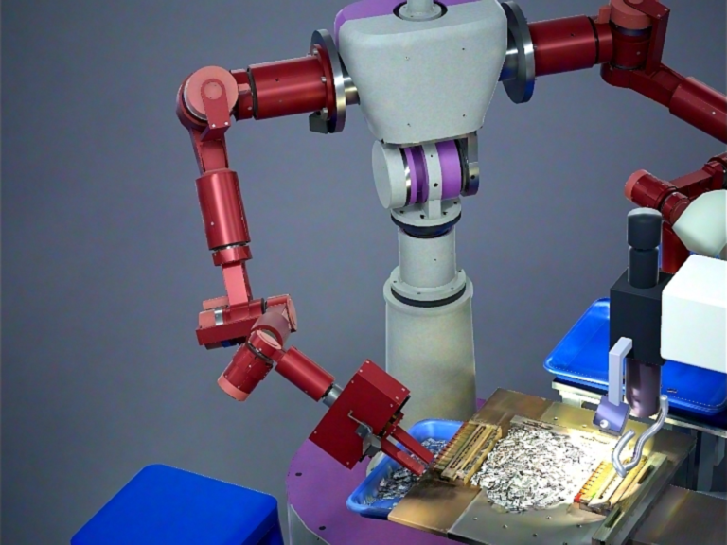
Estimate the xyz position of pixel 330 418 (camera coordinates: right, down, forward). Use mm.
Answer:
(-50, 223, 3583)

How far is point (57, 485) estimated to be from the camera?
16.433ft

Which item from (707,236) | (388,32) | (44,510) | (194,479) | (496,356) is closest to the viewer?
(707,236)

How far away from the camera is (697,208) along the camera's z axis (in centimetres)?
344.6

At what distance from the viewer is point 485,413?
12.417 feet

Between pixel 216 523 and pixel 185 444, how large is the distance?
105.1 centimetres

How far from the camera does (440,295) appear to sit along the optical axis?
13.632 feet

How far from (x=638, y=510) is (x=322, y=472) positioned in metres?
1.04

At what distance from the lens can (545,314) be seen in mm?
5534

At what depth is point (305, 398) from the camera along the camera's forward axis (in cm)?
526.3

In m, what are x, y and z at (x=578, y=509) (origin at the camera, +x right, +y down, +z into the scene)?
(0.325, 0.358, 3.551)

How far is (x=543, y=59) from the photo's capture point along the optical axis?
4.00 metres

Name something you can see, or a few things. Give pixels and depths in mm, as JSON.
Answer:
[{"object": "blue bin", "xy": [353, 504], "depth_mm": 3669}, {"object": "flat brown plate", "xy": [435, 507], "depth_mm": 3570}, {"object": "slotted tray", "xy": [457, 447], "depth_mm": 3679}, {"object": "slotted metal bar", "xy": [600, 536], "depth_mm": 3464}]

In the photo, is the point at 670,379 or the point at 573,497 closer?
the point at 573,497

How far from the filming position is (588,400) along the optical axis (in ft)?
13.05

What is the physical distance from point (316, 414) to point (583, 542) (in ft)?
5.84

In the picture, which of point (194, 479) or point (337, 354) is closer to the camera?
point (194, 479)

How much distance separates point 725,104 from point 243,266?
867mm
